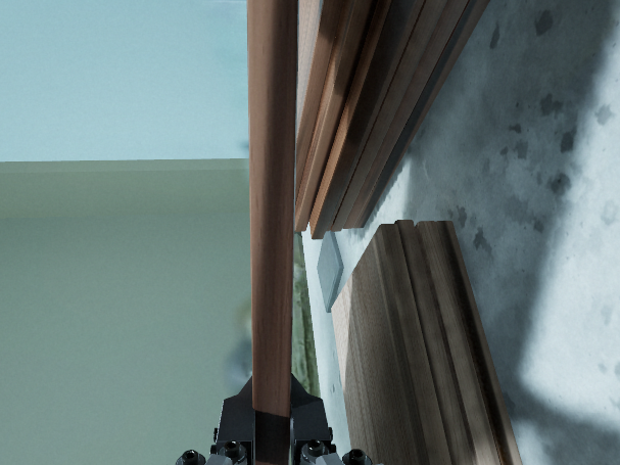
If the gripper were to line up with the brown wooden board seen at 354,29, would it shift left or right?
right

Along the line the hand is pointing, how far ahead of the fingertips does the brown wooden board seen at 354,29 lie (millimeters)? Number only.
142

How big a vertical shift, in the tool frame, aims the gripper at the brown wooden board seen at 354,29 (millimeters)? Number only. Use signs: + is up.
175

